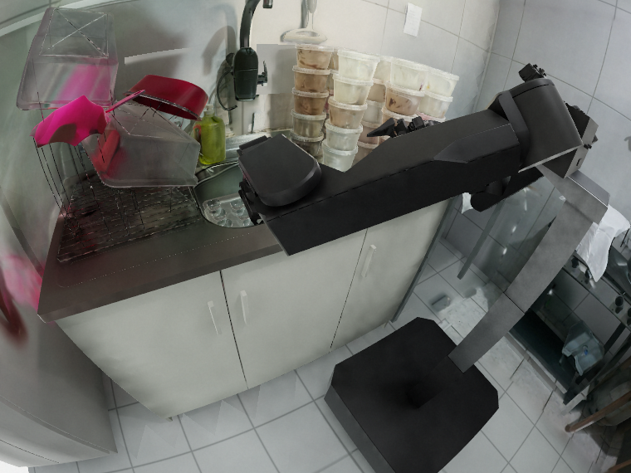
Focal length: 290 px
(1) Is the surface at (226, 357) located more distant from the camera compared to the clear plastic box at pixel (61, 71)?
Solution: yes
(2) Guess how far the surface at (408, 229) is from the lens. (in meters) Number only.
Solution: 0.907
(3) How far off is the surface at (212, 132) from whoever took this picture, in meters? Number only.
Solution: 0.771
